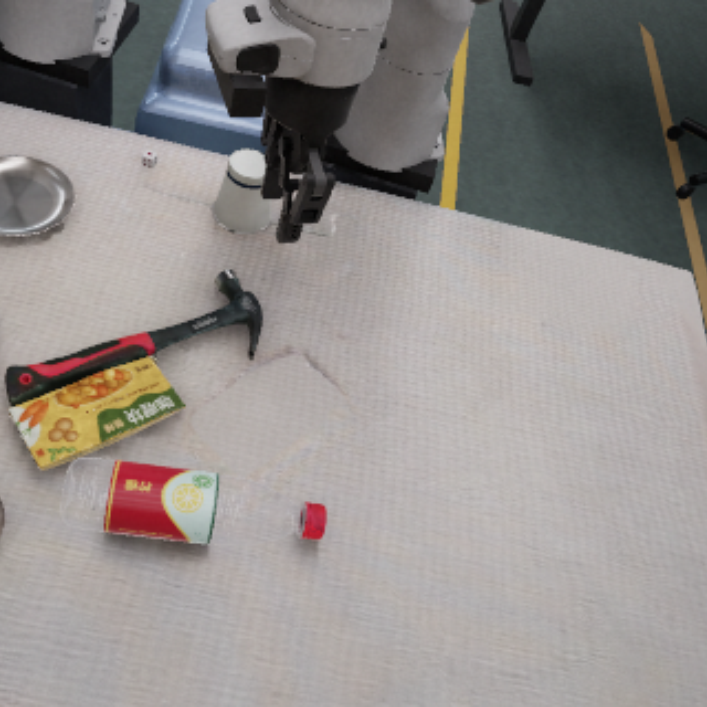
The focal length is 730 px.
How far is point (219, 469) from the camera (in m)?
0.709
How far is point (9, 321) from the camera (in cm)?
76.5
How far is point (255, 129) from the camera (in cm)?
112.7
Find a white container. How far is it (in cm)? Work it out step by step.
Location: (237, 202)
Opposite edges: (232, 152), (245, 233)
Size in pixels = √((245 - 232)² + (233 - 152)²) = 82 px
True size ≈ 9.9 cm
Depth = focal length · true size / size in pixels = 730 · 9.9 / 82 = 88.1 cm
